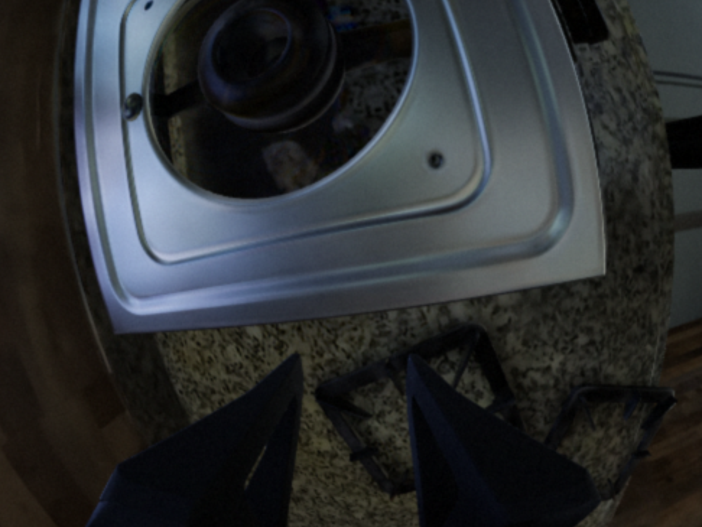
the black burner grate @ [455, 335] behind the dark burner cap @ [279, 93] (depth) = 5in
the spot at [449, 124] behind the spot at [419, 471] (depth) = 2in
the spot at [321, 396] behind the spot at [247, 23] (depth) = 6in
Euclidean the black burner grate @ [455, 335]–the dark burner cap @ [279, 93] = 9in
